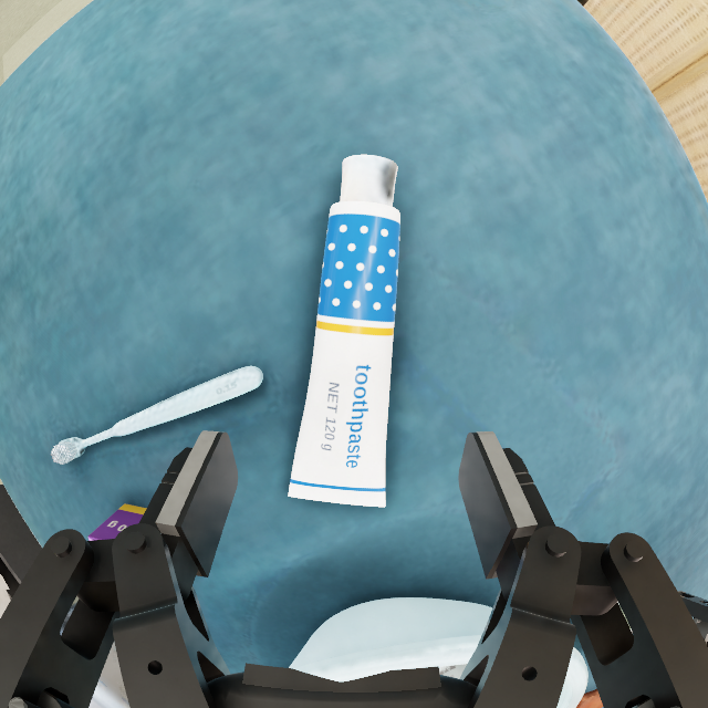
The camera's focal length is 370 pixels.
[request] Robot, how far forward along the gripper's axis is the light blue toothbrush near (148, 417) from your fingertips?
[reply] approx. 3.4 in
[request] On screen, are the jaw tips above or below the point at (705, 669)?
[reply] above
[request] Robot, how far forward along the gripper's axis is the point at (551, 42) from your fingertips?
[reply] approx. 7.6 in
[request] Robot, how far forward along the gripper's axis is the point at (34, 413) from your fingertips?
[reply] approx. 3.5 in
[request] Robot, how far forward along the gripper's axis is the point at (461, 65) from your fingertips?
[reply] approx. 6.9 in
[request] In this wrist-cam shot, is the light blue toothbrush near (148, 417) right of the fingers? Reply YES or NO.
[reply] NO
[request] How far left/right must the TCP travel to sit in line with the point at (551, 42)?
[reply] right 6.2 in
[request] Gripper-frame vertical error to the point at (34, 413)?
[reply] down 2.5 in
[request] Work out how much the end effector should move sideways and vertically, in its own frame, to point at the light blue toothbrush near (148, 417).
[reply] left 5.0 in, then down 2.1 in
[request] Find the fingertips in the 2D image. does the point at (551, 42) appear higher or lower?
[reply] higher
